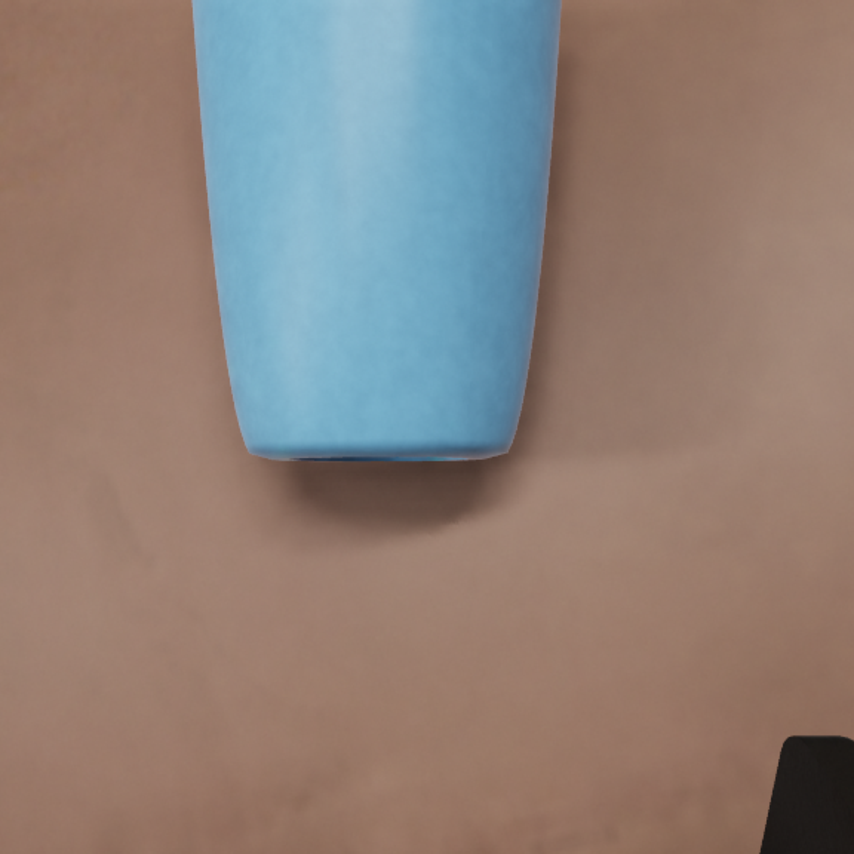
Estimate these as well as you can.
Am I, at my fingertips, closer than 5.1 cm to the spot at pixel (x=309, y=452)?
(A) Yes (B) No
B

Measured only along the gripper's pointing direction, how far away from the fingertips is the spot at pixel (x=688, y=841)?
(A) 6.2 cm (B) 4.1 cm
A

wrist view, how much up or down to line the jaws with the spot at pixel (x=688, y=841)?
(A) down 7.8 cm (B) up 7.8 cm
A

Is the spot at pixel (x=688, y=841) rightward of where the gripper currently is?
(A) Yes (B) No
A

